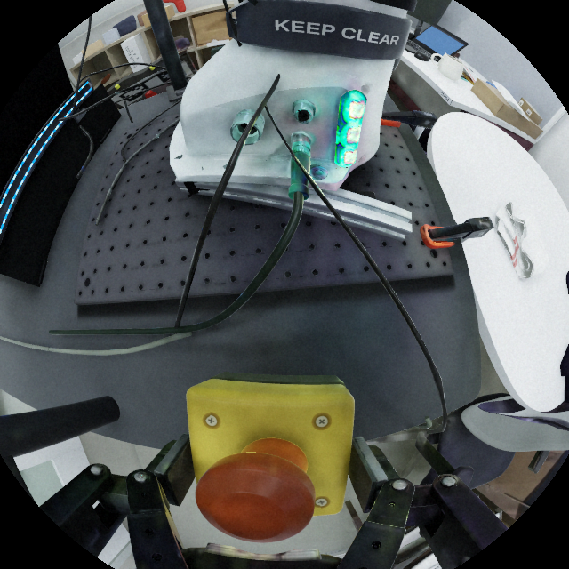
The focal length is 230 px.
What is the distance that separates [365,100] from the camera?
0.345 feet

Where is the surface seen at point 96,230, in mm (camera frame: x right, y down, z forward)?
(-244, -70, 220)

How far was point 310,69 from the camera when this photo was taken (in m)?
0.097

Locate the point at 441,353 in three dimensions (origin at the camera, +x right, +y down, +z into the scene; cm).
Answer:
(16.9, 7.4, 19.8)

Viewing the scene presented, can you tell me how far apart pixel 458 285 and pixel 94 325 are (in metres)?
0.433

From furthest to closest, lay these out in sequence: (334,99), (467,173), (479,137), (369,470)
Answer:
(479,137) → (467,173) → (334,99) → (369,470)

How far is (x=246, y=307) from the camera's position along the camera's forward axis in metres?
0.210

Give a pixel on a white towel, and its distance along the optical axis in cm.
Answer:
[517,237], 28.1 cm

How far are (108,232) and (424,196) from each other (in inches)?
15.56

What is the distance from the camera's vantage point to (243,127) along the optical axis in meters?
0.144

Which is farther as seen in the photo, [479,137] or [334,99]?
[479,137]

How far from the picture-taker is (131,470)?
0.779 metres

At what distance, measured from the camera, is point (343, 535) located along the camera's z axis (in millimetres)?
695

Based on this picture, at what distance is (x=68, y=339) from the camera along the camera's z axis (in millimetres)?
197

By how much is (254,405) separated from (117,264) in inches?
8.98

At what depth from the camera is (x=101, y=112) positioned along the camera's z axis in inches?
9.46

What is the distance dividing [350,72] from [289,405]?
0.187 m

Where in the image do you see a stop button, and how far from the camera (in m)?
(284,445), 0.072 m

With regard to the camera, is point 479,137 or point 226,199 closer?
point 226,199
